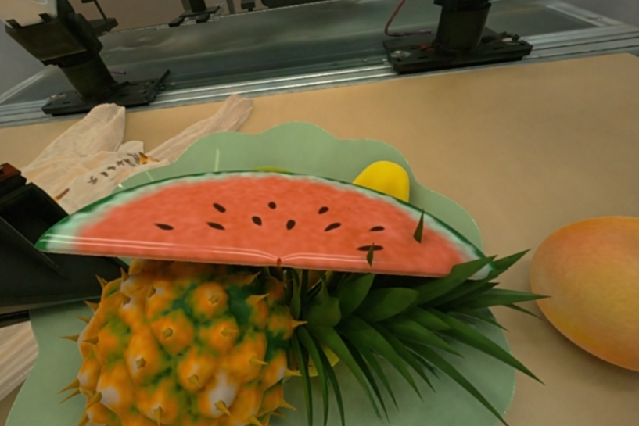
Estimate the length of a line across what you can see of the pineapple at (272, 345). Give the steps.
True size: about 14.8 cm
Edges: (78, 347), (495, 343)
Size in pixels = sqrt((495 - 78)^2 + (347 - 343)^2) = 417 px
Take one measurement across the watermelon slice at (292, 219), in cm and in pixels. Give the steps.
True size: about 14.5 cm
Edges: (84, 206), (457, 230)
Size in pixels = sqrt((457 - 84)^2 + (230 - 206)^2) = 374 px
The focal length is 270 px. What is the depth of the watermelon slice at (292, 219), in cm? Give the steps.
Depth = focal length * true size / size in pixels = 270 * 14.5 / 374 = 10.5 cm
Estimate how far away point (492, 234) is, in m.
0.218
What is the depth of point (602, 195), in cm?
23.1
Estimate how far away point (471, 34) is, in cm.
39.3
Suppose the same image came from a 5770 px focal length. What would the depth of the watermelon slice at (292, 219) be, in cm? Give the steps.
Depth = focal length * true size / size in pixels = 5770 * 14.5 / 374 = 223.7 cm
